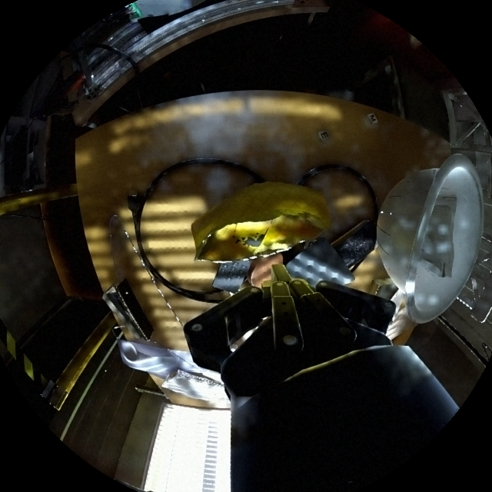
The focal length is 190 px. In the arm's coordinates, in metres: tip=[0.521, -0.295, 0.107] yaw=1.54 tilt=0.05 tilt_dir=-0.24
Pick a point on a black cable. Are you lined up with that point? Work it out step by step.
Black cable: pixel (134, 207)
Going straight down, the gripper lands at: (263, 239)
Offset right in the picture ≈ -0.206 m
Offset up in the picture ≈ 0.061 m
Picture right, in the arm's axes = (cos(yaw), sin(yaw)) = (cos(1.54), sin(1.54)) = (0.031, 1.000)
Picture up, in the arm's axes = (-sin(yaw), cos(yaw)) = (-1.000, 0.031)
Move = offset right * picture right + offset up * picture up = -0.206 * (0.031, 1.000) + 0.061 * (-1.000, 0.031) = (-0.067, -0.204) m
Target = tip + move = (0.521, -0.295) + (-0.067, -0.204) = (0.454, -0.499) m
Length of the move = sqrt((-0.067)^2 + (-0.204)^2) = 0.215 m
Lined up (within 0.02 m)? 0.215 >= 0.02, so no
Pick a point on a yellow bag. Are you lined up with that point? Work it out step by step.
Yellow bag: pixel (287, 201)
Going straight down, the gripper lands at: (263, 239)
Offset right in the picture ≈ 0.031 m
Offset up in the picture ≈ 0.057 m
Picture right, in the arm's axes = (cos(yaw), sin(yaw)) = (cos(1.54), sin(1.54)) = (0.031, 1.000)
Picture up, in the arm's axes = (-sin(yaw), cos(yaw)) = (-1.000, 0.031)
Move = offset right * picture right + offset up * picture up = 0.031 * (0.031, 1.000) + 0.057 * (-1.000, 0.031) = (-0.056, 0.033) m
Target = tip + move = (0.521, -0.295) + (-0.056, 0.033) = (0.465, -0.262) m
Length of the move = sqrt((-0.056)^2 + 0.033^2) = 0.065 m
Lined up (within 0.02 m)? 0.065 >= 0.02, so no
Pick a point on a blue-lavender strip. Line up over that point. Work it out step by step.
Blue-lavender strip: pixel (162, 365)
Going straight down, the gripper lands at: (263, 239)
Offset right in the picture ≈ -0.257 m
Offset up in the picture ≈ -0.333 m
Picture right, in the arm's axes = (cos(yaw), sin(yaw)) = (cos(1.54), sin(1.54)) = (0.031, 1.000)
Picture up, in the arm's axes = (-sin(yaw), cos(yaw)) = (-1.000, 0.031)
Move = offset right * picture right + offset up * picture up = -0.257 * (0.031, 1.000) + (-0.333) * (-1.000, 0.031) = (0.325, -0.267) m
Target = tip + move = (0.521, -0.295) + (0.325, -0.267) = (0.846, -0.562) m
Length of the move = sqrt(0.325^2 + (-0.267)^2) = 0.421 m
Already lined up (within 0.02 m)? 0.421 >= 0.02, so no
